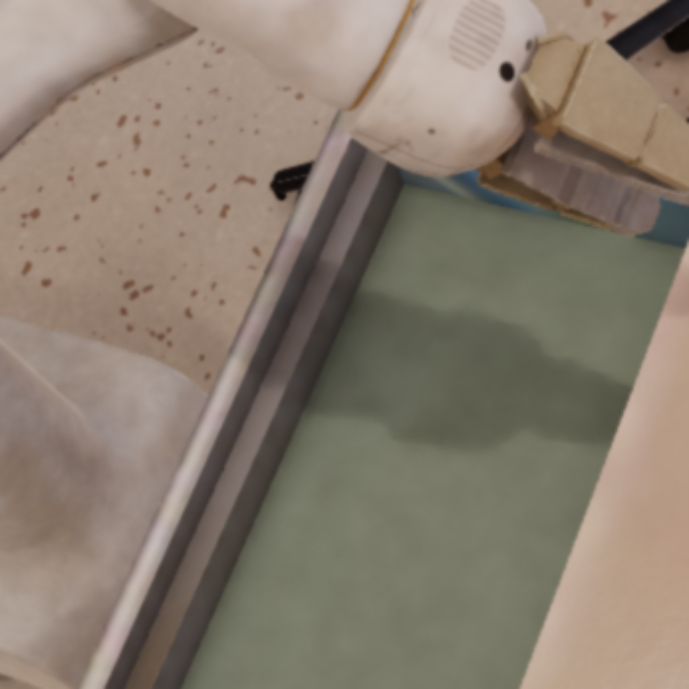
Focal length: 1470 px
- For the log: distance between the spot at pixel (157, 237) and the spot at pixel (199, 598), in millimetres?
- approx. 1013 mm
- For the spot at pixel (157, 237) and the spot at pixel (408, 547), which is farther from the camera?
- the spot at pixel (157, 237)
- Work out how far the spot at pixel (32, 429) is from the camera's viewpoint. Use millimetres.
- approx. 1339 mm
- How far is the spot at pixel (654, 191) from me, looking through this camera, in millimetres?
- approx. 708 mm
- Kindly provide the distance between the spot at pixel (654, 191) and the spot at pixel (443, 263). Use millimetres.
- approx. 400 mm
